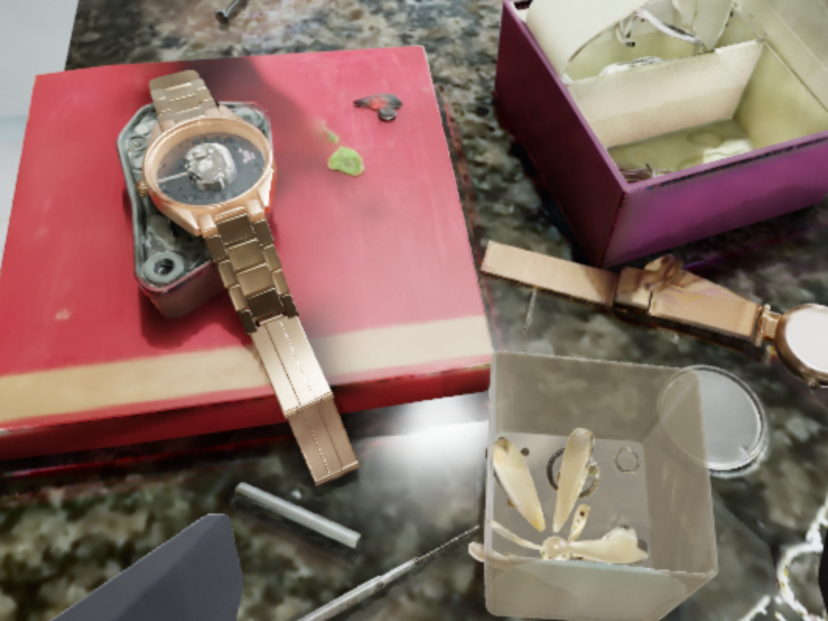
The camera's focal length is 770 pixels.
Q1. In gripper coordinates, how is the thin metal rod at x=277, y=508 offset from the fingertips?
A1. The hand-frame displacement from the fingertips to the thin metal rod at x=277, y=508 is 7.2 centimeters to the left, 8.5 centimeters down and 10.1 centimeters forward.

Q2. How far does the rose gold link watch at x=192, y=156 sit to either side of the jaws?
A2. That's 10.5 centimeters to the left.

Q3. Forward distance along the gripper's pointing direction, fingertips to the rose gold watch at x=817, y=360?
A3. The rose gold watch at x=817, y=360 is 15.7 centimeters ahead.

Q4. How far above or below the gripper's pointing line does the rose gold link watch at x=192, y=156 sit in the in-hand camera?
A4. 1.0 centimeters up.

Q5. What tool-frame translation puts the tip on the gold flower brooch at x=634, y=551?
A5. To get to the gold flower brooch at x=634, y=551: 3.6 centimeters to the right, 8.6 centimeters down and 8.6 centimeters forward.

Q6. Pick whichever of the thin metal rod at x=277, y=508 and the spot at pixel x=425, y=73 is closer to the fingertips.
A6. the thin metal rod at x=277, y=508

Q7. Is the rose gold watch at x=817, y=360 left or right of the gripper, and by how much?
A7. Estimate: 11.1 centimeters to the right.

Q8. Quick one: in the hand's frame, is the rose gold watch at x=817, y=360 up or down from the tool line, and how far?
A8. The up/down move of the end effector in its own frame that lines it up with the rose gold watch at x=817, y=360 is 6.3 centimeters down.

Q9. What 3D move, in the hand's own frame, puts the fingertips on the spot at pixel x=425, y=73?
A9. The TCP reaches the spot at pixel x=425, y=73 after a tool-frame translation of 3.6 centimeters to the left, 2.0 centimeters up and 25.2 centimeters forward.

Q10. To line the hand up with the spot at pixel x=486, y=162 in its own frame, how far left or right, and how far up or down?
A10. Aligning the claw with the spot at pixel x=486, y=162 in the tool frame takes 0.9 centimeters to the left and 1.5 centimeters down.

